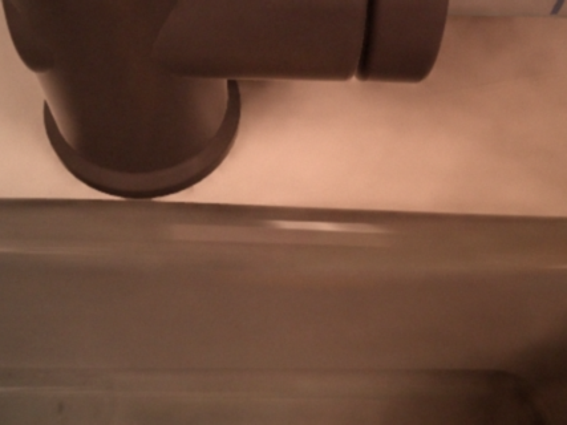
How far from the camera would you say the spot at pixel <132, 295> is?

It's about 13.7 cm away.

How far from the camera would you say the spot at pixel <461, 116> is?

It's about 14.6 cm away.

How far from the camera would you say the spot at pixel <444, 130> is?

It's about 14.5 cm away.

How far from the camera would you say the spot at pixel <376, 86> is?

It's about 14.8 cm away.

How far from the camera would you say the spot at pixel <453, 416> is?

It's about 18.4 cm away.

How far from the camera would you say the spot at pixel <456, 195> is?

It's about 13.9 cm away.

